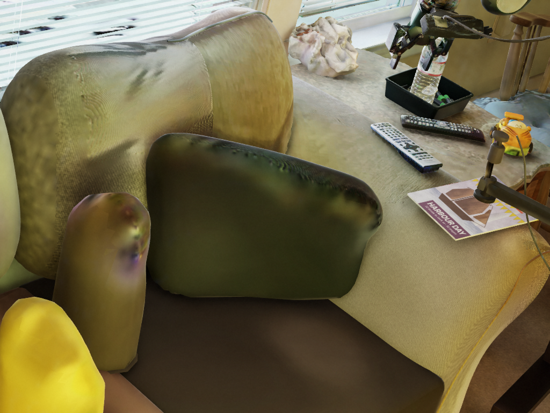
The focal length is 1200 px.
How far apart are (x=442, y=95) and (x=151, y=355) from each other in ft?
4.023

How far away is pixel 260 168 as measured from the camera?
7.230 feet

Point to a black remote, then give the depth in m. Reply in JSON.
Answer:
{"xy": [413, 122], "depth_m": 2.883}

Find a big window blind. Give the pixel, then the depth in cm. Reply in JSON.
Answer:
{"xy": [25, 31], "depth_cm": 251.8}

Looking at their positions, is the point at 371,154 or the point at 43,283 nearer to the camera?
the point at 43,283

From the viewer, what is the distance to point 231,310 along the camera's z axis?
2.315 m

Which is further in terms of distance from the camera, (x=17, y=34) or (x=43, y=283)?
(x=17, y=34)

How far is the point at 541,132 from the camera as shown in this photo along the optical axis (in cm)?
330.2

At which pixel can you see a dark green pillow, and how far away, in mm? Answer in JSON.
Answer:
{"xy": [219, 190], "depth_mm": 2186}

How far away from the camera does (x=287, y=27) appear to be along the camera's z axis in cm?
309.0

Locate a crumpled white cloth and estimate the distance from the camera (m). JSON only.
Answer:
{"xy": [319, 58], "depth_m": 3.026}

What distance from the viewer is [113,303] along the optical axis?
6.685 feet

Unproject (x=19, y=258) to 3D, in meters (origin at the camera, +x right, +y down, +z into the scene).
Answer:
(-0.474, 0.097, 2.226)

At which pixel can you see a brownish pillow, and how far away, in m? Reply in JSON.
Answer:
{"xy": [119, 235], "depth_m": 1.986}

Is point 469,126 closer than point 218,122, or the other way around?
point 218,122

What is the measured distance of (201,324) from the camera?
2260 millimetres

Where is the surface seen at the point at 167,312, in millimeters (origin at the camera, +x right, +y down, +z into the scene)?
(-203, 200, 2274)

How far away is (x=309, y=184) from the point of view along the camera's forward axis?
222.6 cm

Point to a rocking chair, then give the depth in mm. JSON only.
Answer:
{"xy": [512, 86], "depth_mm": 3396}

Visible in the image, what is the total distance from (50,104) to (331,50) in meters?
1.073

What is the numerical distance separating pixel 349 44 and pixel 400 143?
647 mm

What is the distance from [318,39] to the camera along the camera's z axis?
9.884 ft

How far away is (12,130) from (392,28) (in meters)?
0.821
